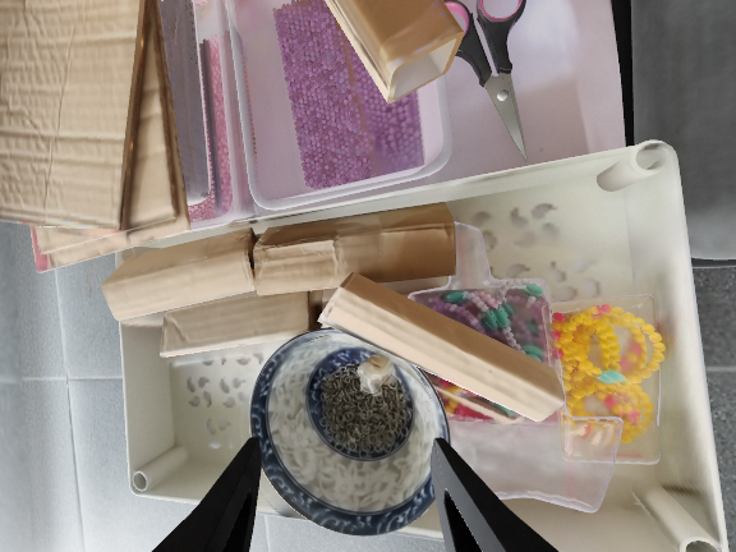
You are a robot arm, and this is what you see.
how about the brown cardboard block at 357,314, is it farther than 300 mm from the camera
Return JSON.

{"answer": false}

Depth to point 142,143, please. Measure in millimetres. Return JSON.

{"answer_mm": 162}

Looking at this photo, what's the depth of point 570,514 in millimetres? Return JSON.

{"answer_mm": 207}

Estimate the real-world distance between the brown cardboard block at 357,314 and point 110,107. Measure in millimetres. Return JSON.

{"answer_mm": 162}

